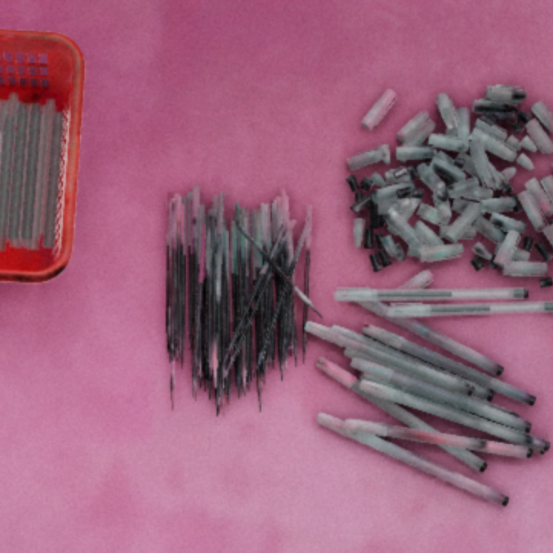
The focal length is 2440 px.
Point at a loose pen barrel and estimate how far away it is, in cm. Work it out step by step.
Position in the image: (52, 165)
Endpoints: (48, 248), (58, 112)
Span in pixels = √((58 - 48)² + (248 - 112)²) = 136 px
Physical span ≈ 11.7 cm
Distance from the camera = focal length × physical span / span in pixels = 2440 × 11.7 / 136 = 209.9 cm
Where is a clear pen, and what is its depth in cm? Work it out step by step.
Position in the image: (446, 295)
Endpoints: (378, 295), (523, 293)
Span in pixels = √((523 - 378)² + (295 - 293)²) = 145 px
Physical span ≈ 12.1 cm
Distance from the camera = focal length × physical span / span in pixels = 2440 × 12.1 / 145 = 203.6 cm
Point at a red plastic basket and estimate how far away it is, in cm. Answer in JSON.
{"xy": [65, 83], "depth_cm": 205.0}
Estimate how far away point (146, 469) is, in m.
2.020
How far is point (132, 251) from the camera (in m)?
2.056
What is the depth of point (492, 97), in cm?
205.3
